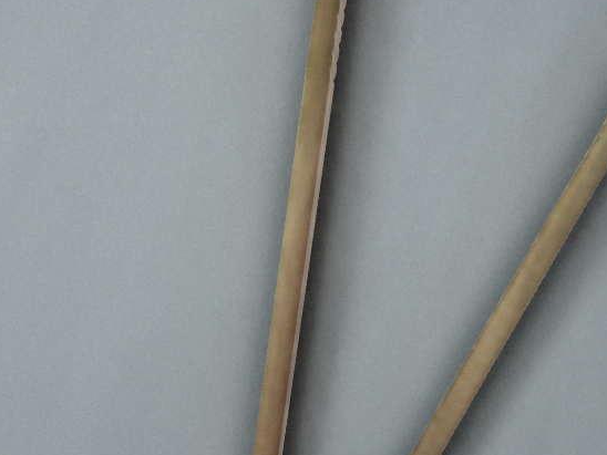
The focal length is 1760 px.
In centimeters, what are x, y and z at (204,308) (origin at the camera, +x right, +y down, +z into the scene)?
(-1.8, 1.4, 31.6)

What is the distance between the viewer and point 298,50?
1.053 ft

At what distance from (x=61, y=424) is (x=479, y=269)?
79 millimetres

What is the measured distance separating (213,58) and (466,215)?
2.14 inches

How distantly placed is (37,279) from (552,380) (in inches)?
3.69

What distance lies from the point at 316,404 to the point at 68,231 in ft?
0.18

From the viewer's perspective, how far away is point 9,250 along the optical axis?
0.32m

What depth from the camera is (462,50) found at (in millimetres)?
319

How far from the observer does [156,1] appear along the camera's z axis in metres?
0.32

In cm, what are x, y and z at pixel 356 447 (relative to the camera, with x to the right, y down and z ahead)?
(0.9, 3.9, 31.1)

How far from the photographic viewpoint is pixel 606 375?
12.17 inches

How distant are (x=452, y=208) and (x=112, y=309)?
0.06 metres

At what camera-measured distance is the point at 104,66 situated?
0.32 meters

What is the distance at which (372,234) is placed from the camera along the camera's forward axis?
31.6 centimetres

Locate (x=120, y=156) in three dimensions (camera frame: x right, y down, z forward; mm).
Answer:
(-33, -13, 321)

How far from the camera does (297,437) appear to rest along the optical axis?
0.31 m

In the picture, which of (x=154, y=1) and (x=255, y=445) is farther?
(x=154, y=1)

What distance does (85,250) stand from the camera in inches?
12.57
